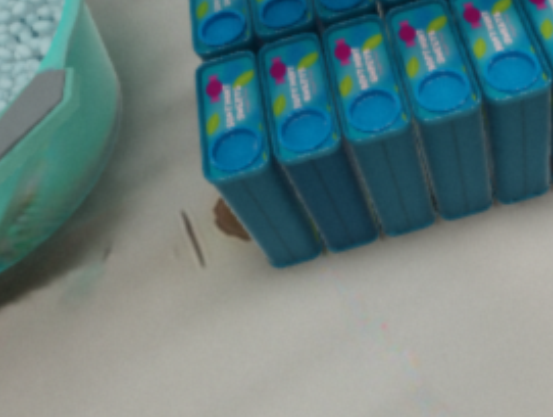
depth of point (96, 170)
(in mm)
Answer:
509 millimetres.
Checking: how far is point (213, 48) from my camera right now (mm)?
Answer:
412 millimetres.
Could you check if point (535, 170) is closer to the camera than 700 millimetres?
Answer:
Yes.
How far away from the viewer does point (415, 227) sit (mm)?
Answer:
416 millimetres.
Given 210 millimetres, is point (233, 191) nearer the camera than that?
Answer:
No.
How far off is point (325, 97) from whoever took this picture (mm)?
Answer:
367 millimetres.
